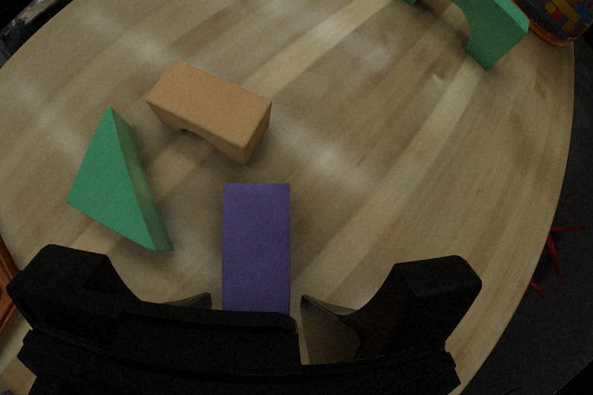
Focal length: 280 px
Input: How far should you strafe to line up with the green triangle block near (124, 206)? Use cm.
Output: left by 8 centimeters
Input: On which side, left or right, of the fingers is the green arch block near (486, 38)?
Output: right
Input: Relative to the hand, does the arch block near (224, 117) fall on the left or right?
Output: left
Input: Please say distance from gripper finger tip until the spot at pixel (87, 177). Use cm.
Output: 13 centimeters
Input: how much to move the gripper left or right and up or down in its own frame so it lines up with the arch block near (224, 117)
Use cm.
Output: left by 2 centimeters, up by 9 centimeters
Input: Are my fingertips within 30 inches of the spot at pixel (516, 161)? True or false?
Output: true
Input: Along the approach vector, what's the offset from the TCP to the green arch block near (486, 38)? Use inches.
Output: 5 inches
